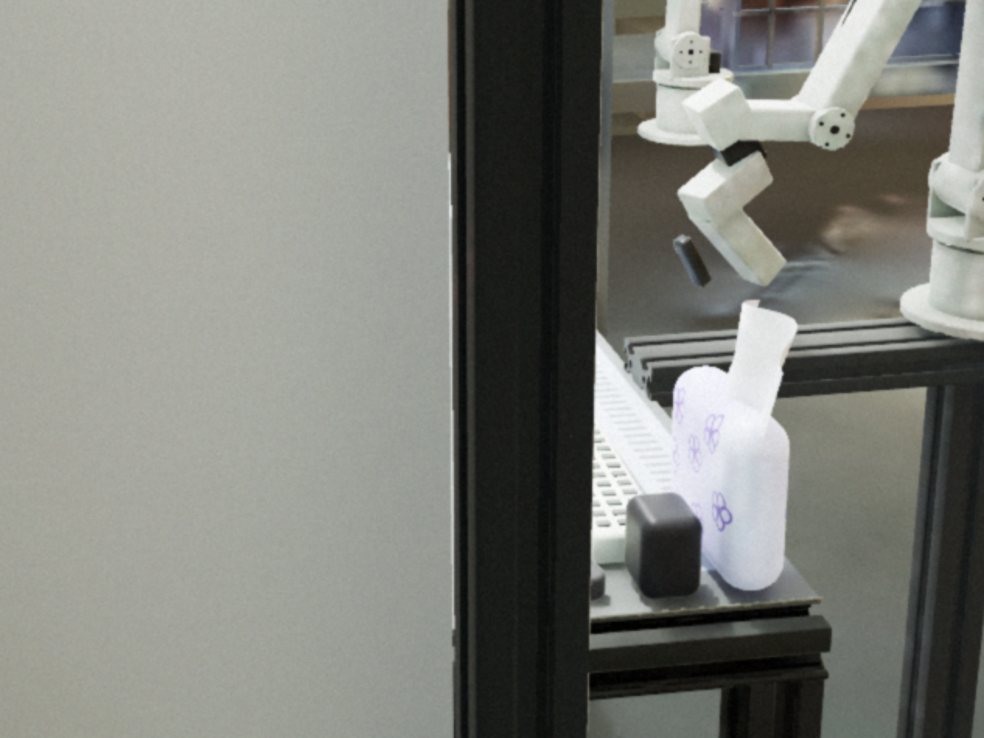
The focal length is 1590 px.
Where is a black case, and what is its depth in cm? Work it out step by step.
Pixel: (664, 563)
Edge pixels: (663, 492), (663, 599)
Size in pixels = 599 - 492 = 107 px
Physical size: about 5.5 cm
Depth = focal length * physical size / size in pixels = 1590 * 5.5 / 107 = 81.7 cm
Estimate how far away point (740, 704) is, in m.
0.814
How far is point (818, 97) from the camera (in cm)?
104.0
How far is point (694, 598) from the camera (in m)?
0.816
